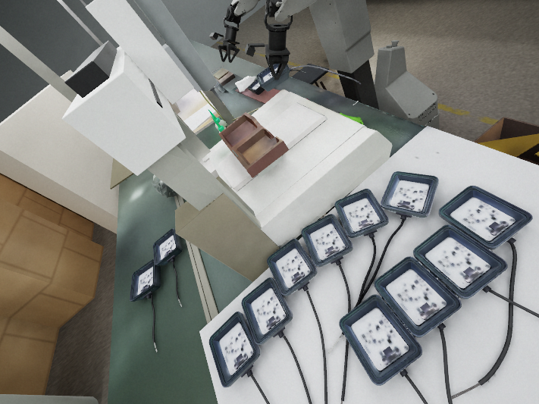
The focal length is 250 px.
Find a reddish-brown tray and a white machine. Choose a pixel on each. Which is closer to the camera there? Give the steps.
Reddish-brown tray: pixel (267, 153), depth ~ 66.3 cm
White machine: pixel (141, 92), depth ~ 36.2 cm
Compare the depths: 36.2 < 66.3
Answer: white machine
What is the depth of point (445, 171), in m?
0.65
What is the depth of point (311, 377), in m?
0.51
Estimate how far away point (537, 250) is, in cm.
47.2
